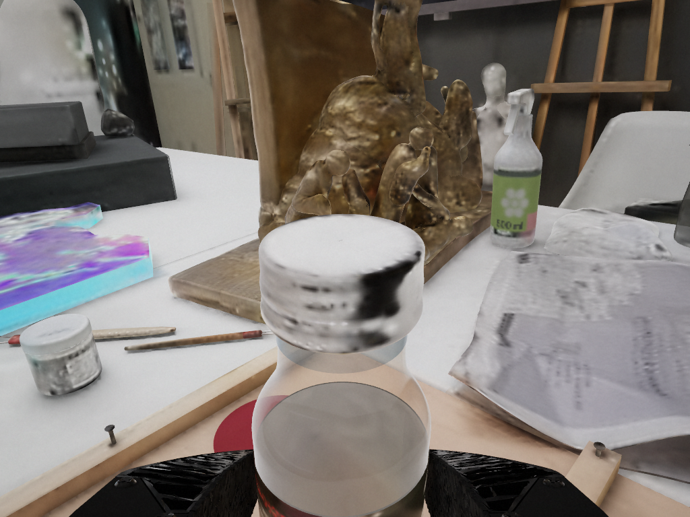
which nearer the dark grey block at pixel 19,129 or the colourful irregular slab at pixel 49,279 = The colourful irregular slab.
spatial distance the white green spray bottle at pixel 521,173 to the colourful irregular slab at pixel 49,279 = 66.8 centimeters.
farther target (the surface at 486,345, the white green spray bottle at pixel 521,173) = The white green spray bottle at pixel 521,173.
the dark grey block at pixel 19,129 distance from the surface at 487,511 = 129.8 centimeters.
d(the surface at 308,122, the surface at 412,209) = 19.4 centimeters.
